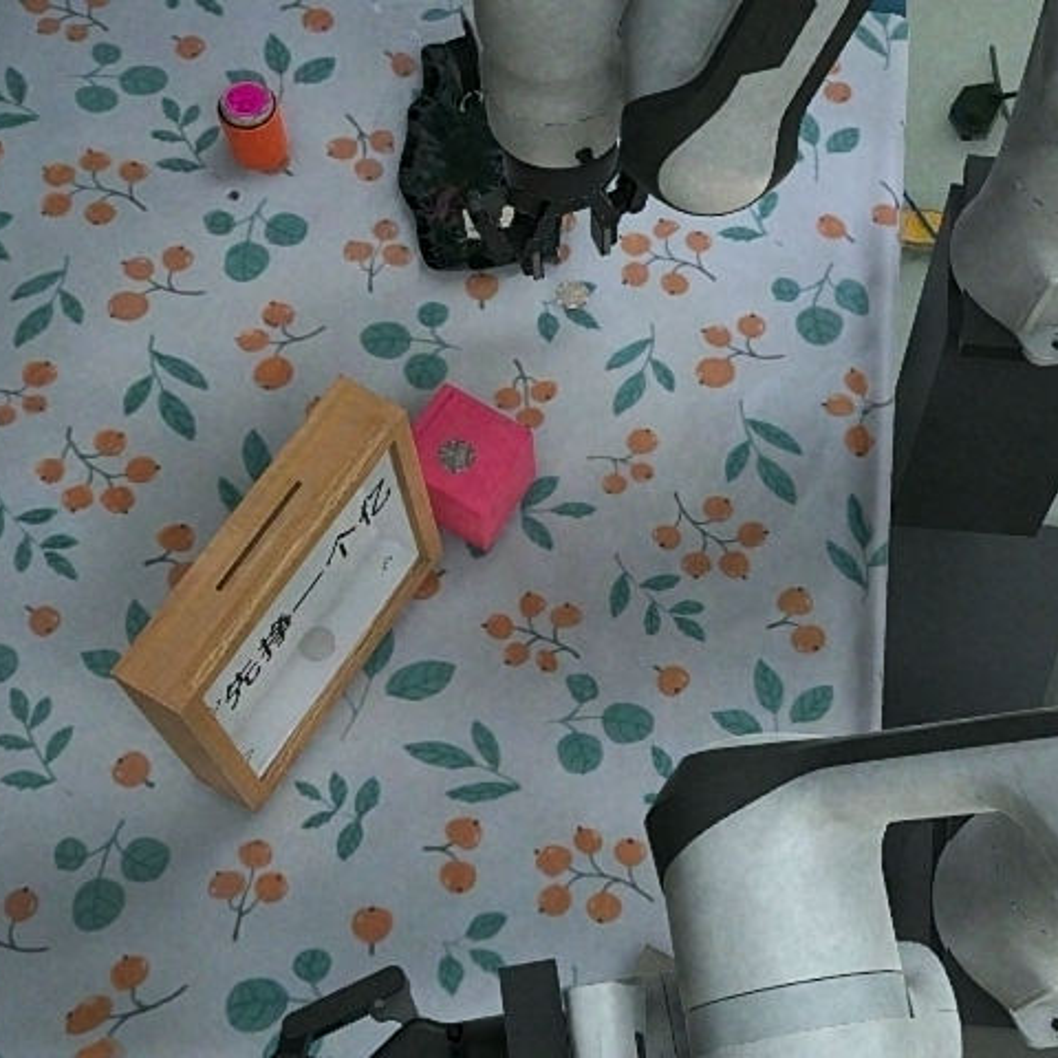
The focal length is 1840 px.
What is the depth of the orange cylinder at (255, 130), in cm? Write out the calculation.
Actual size: about 6.7 cm
Edge pixels: (239, 82), (267, 167)
Size in the image = sqrt((267 - 239)^2 + (167 - 82)^2) = 89 px
Distance from the camera = focal length * actual size / size in the image = 1840 * 6.7 / 89 = 138.5 cm
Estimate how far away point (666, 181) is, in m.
1.03
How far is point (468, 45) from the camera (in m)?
1.18
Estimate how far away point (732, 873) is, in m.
0.77
